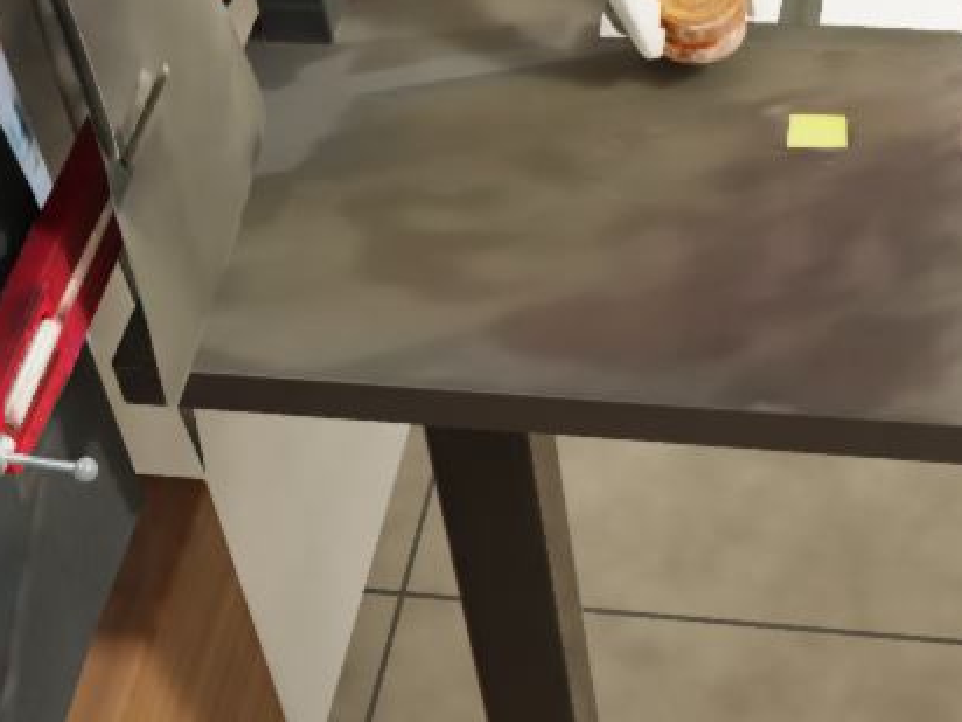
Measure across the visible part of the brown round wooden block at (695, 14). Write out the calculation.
True span ≈ 2.8 cm
Edges: (660, 20), (744, 6)
Apparent span = √((744 - 660)² + (20 - 6)²) = 85 px
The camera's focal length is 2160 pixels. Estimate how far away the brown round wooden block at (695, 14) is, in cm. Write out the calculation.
Depth = focal length · true span / apparent span = 2160 · 2.8 / 85 = 71.2 cm
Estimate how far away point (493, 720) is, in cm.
81.3
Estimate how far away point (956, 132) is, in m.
0.697
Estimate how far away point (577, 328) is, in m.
0.648
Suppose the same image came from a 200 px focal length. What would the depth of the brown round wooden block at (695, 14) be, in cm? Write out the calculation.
Depth = focal length · true span / apparent span = 200 · 2.8 / 85 = 6.6 cm
